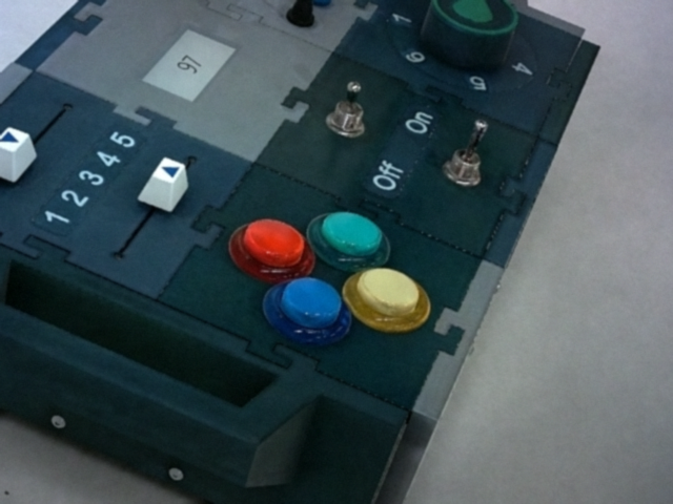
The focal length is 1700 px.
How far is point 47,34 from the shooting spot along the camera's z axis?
0.727m

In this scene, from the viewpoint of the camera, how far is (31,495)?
636mm

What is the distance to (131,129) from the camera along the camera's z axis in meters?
0.689

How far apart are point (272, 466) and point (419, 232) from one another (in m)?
0.132

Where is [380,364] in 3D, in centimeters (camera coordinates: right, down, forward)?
(1.6, 4.1, 62.0)

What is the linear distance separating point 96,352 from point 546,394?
0.244 metres

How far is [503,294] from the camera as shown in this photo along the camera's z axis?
800 millimetres

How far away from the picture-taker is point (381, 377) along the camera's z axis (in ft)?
2.016

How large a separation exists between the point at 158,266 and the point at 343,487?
0.349 feet

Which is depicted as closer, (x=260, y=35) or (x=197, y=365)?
(x=197, y=365)

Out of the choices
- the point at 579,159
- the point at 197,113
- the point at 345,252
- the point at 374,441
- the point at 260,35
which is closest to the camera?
the point at 374,441

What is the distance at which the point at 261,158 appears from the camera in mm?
697

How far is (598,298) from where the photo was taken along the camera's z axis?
816 millimetres

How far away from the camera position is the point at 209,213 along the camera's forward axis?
2.168 ft

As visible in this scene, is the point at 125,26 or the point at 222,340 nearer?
the point at 222,340

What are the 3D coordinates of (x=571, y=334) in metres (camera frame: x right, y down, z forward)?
(0.109, 0.038, 0.790)

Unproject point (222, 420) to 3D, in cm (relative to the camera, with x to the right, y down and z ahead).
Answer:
(-3.9, 5.7, 57.8)

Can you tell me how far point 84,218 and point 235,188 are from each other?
0.220 ft

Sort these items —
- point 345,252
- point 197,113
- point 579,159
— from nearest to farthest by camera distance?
point 345,252, point 197,113, point 579,159

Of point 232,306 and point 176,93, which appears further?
point 176,93

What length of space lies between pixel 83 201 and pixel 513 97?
0.750ft

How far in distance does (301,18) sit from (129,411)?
261mm

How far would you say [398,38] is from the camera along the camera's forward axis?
2.608 feet
